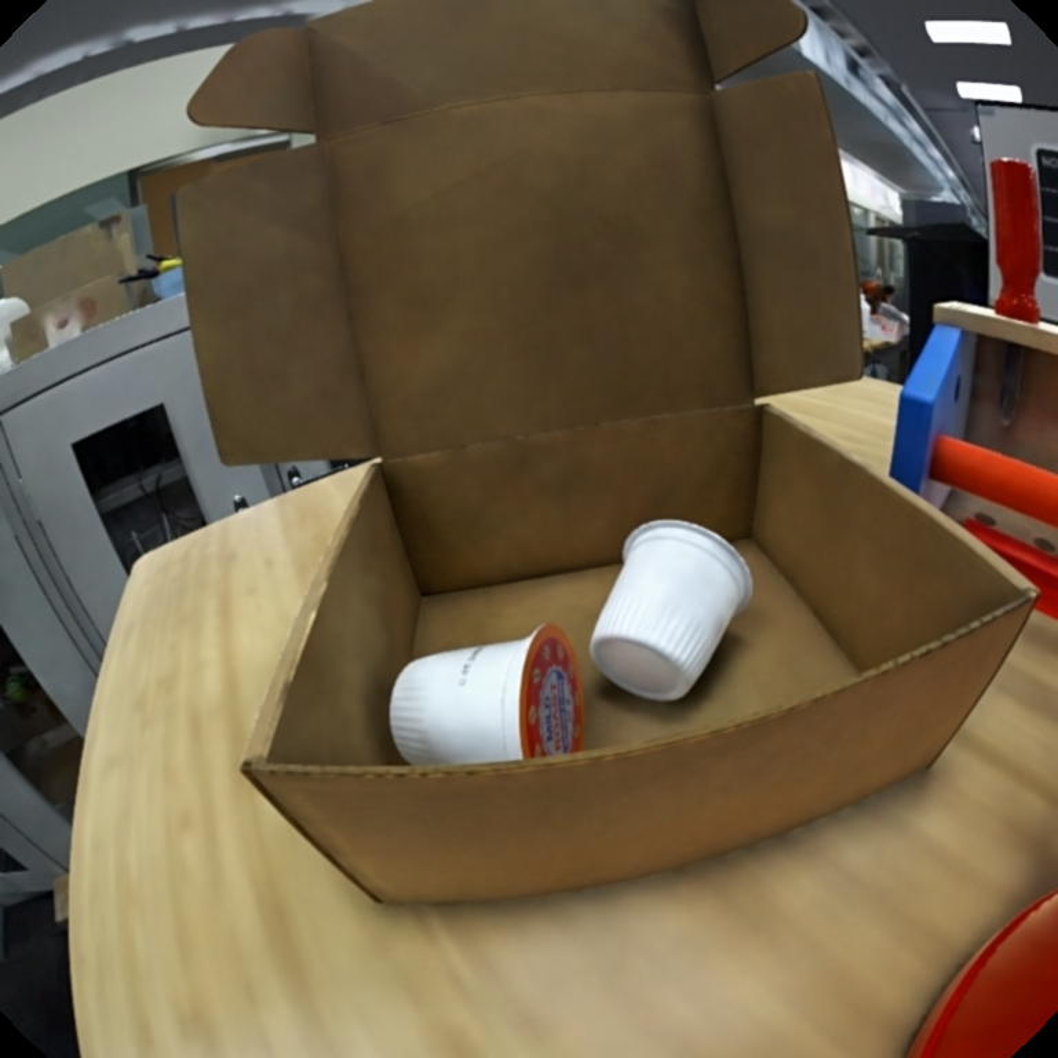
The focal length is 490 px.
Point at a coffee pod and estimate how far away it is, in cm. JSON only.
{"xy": [652, 616], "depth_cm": 13.9}
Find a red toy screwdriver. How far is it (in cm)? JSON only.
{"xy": [1020, 289], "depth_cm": 12.5}
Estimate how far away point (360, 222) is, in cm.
15.9
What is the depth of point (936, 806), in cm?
9.4
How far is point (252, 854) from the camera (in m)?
0.12
